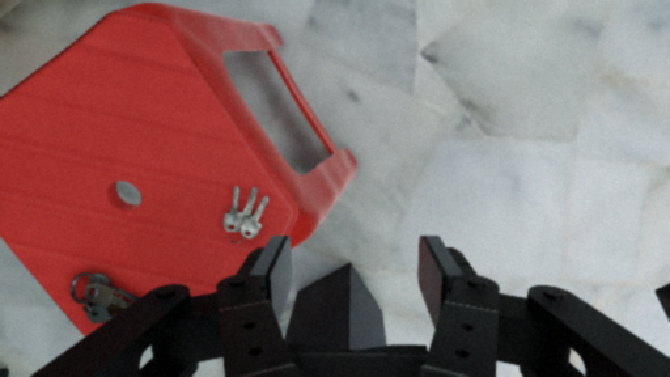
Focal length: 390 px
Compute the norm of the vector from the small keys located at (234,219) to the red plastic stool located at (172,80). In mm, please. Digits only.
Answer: 139
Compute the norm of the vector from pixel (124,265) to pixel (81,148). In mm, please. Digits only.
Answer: 122
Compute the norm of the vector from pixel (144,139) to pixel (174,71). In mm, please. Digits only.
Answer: 70
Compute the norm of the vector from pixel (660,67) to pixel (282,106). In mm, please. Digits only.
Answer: 733
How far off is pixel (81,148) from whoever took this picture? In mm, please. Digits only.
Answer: 370
